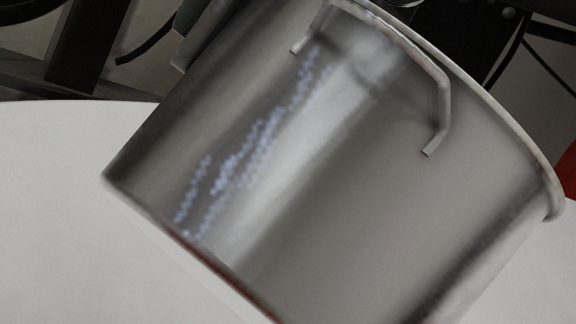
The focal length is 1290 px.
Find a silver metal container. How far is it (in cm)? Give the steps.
Pixel: (283, 204)
Edge pixels: (194, 62), (478, 298)
Size in pixels = √((478 − 194)² + (298 − 62)²) = 369 px
Real size ≈ 8.5 cm
Distance = focal length × real size ÷ size in pixels = 1290 × 8.5 ÷ 369 = 29.7 cm
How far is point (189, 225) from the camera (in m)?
0.275
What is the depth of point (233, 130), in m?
0.280
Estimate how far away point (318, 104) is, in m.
0.276
